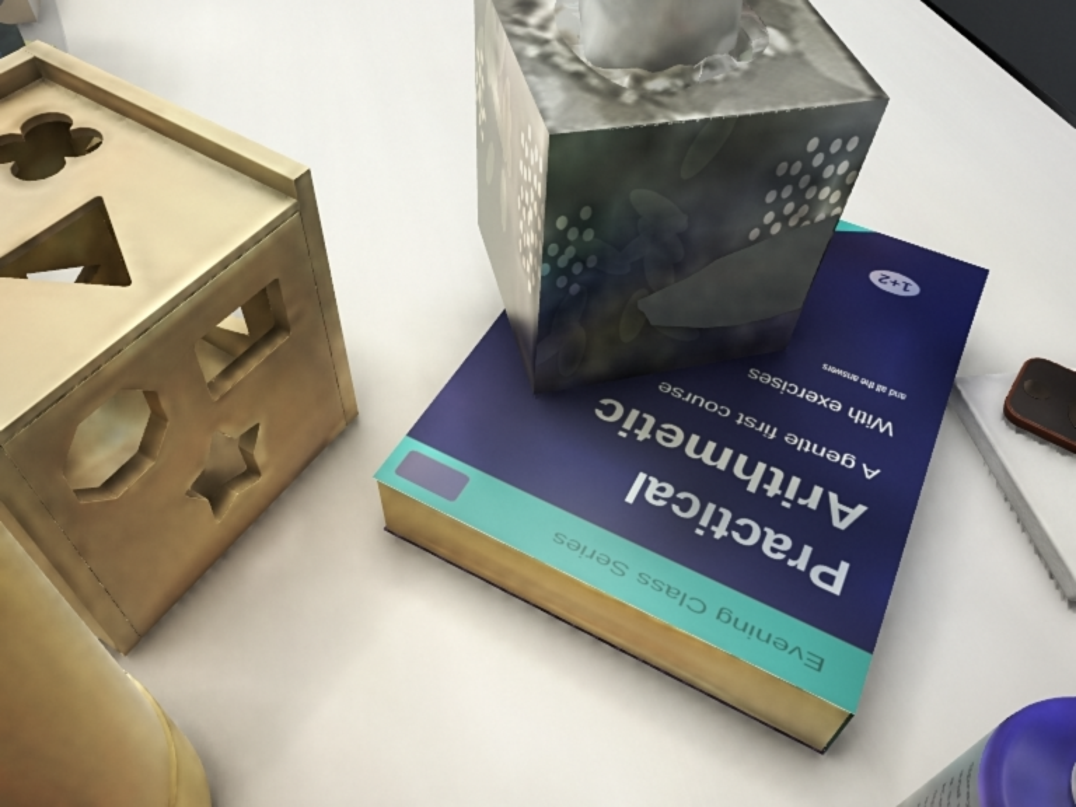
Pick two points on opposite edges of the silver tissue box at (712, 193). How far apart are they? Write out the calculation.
Actual span ≈ 15.6 cm
Edge pixels: (478, 197), (851, 191)
Span in pixels = √((851 − 478)² + (197 − 191)²) = 373 px
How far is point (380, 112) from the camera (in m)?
0.566
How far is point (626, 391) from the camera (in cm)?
37.6
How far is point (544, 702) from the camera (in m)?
0.335
